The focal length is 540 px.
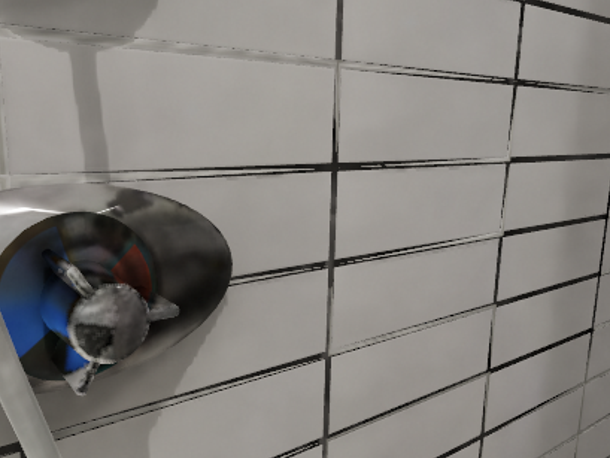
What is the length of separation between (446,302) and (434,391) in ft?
0.326

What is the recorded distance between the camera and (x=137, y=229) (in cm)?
29.1

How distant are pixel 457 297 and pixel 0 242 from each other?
409 mm

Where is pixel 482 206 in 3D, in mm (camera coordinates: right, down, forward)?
(167, -21, 533)

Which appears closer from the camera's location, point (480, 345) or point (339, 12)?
point (339, 12)

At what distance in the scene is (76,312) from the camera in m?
0.224

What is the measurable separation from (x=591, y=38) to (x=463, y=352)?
1.194 ft

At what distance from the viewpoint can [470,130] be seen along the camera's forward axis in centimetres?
50.3

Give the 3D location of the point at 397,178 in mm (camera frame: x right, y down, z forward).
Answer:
(74, -41, 451)

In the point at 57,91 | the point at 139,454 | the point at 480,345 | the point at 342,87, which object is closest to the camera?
the point at 57,91

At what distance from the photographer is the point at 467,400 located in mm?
569

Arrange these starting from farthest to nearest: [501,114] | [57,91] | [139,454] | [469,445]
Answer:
[469,445] > [501,114] > [139,454] > [57,91]

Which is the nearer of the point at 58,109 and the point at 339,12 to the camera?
the point at 58,109

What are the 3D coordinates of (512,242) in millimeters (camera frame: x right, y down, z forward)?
(211, 14, 577)

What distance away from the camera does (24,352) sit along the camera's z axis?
0.843 feet

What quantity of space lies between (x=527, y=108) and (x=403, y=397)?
30.6cm

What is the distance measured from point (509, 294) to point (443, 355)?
11.3 centimetres

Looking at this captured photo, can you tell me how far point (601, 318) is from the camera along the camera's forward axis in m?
0.744

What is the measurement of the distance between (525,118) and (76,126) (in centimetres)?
43.9

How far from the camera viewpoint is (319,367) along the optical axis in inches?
16.76

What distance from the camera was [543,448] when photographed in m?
0.697

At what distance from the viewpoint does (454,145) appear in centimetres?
49.1

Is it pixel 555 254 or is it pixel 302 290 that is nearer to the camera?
pixel 302 290
